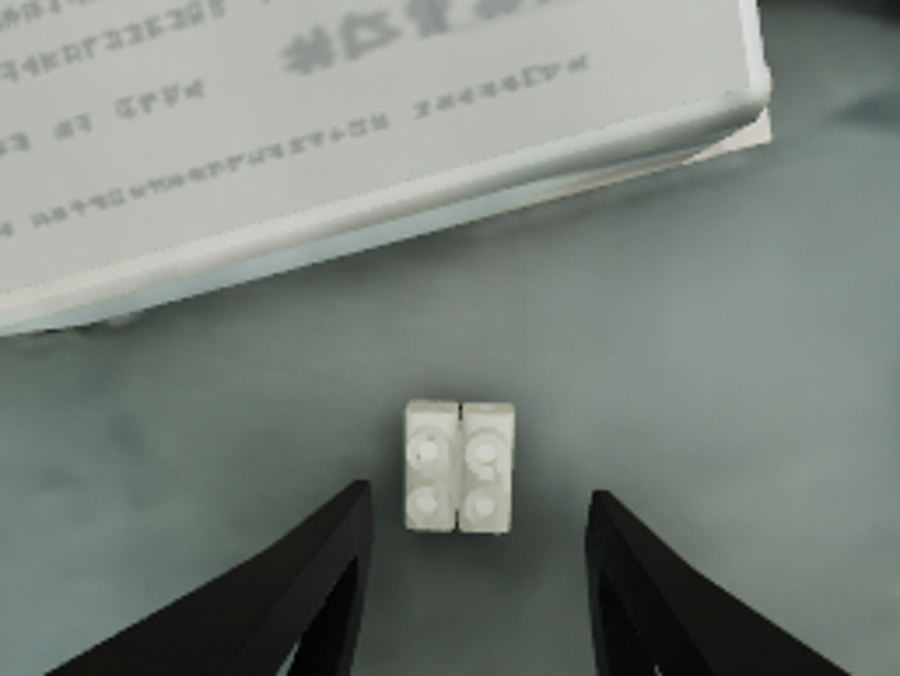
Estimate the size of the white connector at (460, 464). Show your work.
Real size ≈ 2.1 cm
Edges: (460, 421), (460, 528)
Size in pixels = 528 − 421 = 107 px
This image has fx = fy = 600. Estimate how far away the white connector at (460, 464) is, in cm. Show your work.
Distance from the camera = focal length × real size ÷ size in pixels = 600 × 2.1 ÷ 107 = 11.8 cm
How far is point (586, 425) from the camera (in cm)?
12.2
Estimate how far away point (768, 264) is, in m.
0.11
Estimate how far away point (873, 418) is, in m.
0.12
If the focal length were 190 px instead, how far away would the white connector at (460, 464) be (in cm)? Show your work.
Distance from the camera = focal length × real size ÷ size in pixels = 190 × 2.1 ÷ 107 = 3.7 cm
